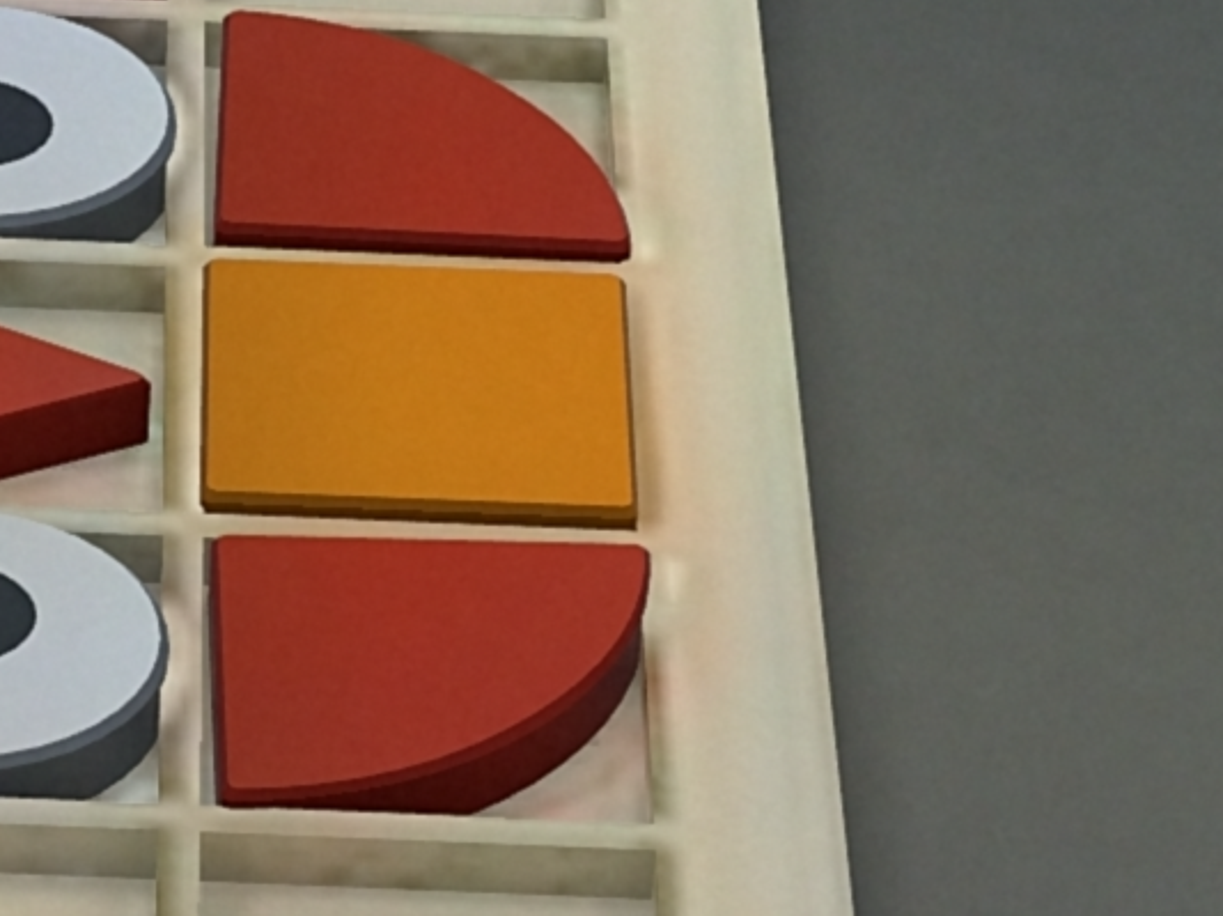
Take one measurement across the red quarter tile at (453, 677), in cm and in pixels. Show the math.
Actual size ≈ 2.5 cm
Edges: (211, 672), (630, 681)
Size in pixels = √((630 - 211)² + (681 - 672)²) = 419 px
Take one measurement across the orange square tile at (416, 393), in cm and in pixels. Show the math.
Actual size ≈ 2.6 cm
Edges: (201, 385), (632, 402)
Size in pixels = √((632 - 201)² + (402 - 385)²) = 431 px
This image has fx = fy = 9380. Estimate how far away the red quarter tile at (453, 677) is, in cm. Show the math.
Distance from the camera = focal length × actual size / size in pixels = 9380 × 2.5 / 419 = 56.0 cm
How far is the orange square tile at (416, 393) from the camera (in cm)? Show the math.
Distance from the camera = focal length × actual size / size in pixels = 9380 × 2.6 / 431 = 56.6 cm
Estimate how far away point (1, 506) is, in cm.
55.6
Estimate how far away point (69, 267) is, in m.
0.579
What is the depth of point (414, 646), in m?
0.544
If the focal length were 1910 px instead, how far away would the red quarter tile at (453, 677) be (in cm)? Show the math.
Distance from the camera = focal length × actual size / size in pixels = 1910 × 2.5 / 419 = 11.4 cm
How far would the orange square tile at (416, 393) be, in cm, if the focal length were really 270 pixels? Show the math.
Distance from the camera = focal length × actual size / size in pixels = 270 × 2.6 / 431 = 1.6 cm
